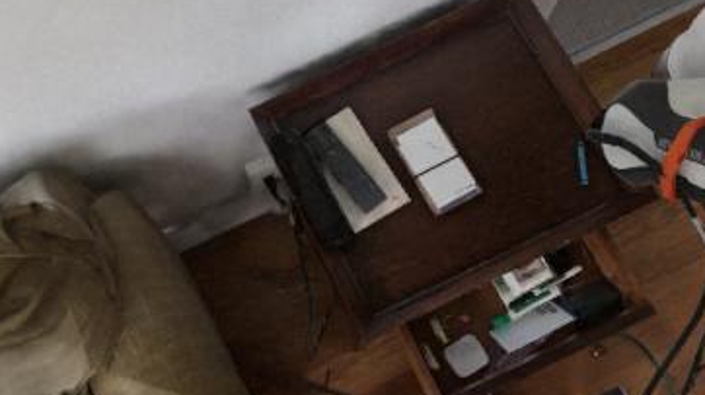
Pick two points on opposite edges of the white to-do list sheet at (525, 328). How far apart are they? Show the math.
True size: about 12.6 cm
Edge pixels: (498, 342), (566, 308)
Size in pixels = sqrt((566 - 498)^2 + (342 - 308)^2) = 76 px
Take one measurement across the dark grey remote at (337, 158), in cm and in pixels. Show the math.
True size: about 17.2 cm
Edge pixels: (311, 126), (376, 206)
Size in pixels = sqrt((376 - 311)^2 + (206 - 126)^2) = 103 px
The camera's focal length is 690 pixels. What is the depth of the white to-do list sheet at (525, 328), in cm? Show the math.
Depth = focal length * true size / size in pixels = 690 * 12.6 / 76 = 114.4 cm
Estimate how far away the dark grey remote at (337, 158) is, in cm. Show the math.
Depth = focal length * true size / size in pixels = 690 * 17.2 / 103 = 115.2 cm
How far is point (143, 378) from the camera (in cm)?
103.0
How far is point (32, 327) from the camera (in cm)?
95.2
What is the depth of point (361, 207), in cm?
109.3
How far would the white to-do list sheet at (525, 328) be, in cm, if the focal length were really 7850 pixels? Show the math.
Depth = focal length * true size / size in pixels = 7850 * 12.6 / 76 = 1301.4 cm
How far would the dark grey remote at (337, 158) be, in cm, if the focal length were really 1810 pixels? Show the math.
Depth = focal length * true size / size in pixels = 1810 * 17.2 / 103 = 302.3 cm
